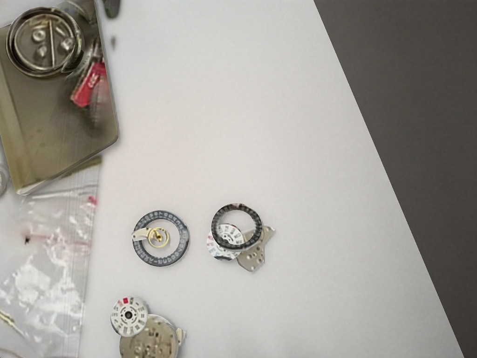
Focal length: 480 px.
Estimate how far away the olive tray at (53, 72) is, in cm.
22.7
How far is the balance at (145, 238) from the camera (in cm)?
21.3
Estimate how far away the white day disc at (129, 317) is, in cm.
20.6
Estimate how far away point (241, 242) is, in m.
0.219
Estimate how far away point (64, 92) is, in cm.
22.5
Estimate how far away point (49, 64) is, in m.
0.223
